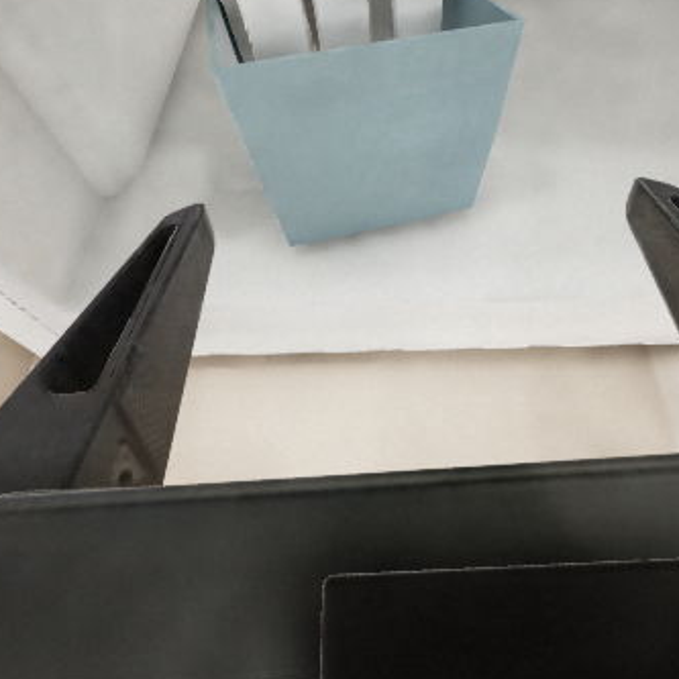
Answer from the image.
From where this photo was taken, how far away is the spot at column 1, row 398 (mm)?

238 millimetres.

I'd like the distance from the camera to the spot at column 661, row 337. Answer in mm.

199 millimetres.

From where the camera is, is the spot at column 74, row 463 the more distant one compared to the spot at column 284, row 78?

No.

What depth does the camera see the spot at column 486, row 414 at (mm)?

218 millimetres.

what depth is the spot at column 600, row 525 at
Answer in mm.

46 millimetres.

What is the distance between the spot at column 661, row 337 and the spot at column 337, row 272, measured point to point (mm)?

138 millimetres.

Tell me how far into the scene the spot at column 337, row 272 sits, measured from the camera. Answer in mm.

190 millimetres.

Estimate how far the spot at column 486, row 414 lies from the spot at column 74, row 463 in the physical scene. Answer in mm.

178 millimetres.

